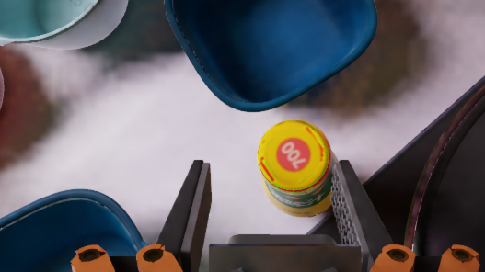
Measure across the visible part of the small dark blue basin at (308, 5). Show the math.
Real size ≈ 18.6 cm
Edges: (173, 32), (375, 32)
Apparent size = 375 − 173 = 202 px
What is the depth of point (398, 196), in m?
0.451
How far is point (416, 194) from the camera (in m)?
0.298
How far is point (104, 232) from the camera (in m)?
0.472
